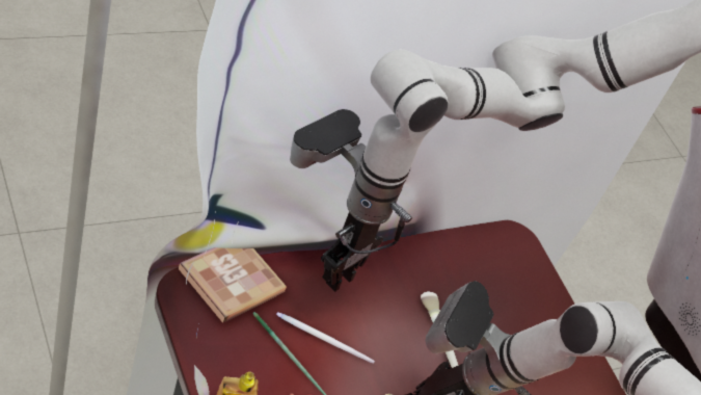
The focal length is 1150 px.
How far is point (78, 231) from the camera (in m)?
1.520
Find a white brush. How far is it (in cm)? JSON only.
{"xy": [346, 347], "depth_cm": 152.5}
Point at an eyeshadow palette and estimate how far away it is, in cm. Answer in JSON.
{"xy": [221, 273], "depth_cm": 153.4}
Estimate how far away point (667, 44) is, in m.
1.299
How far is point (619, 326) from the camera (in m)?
1.200
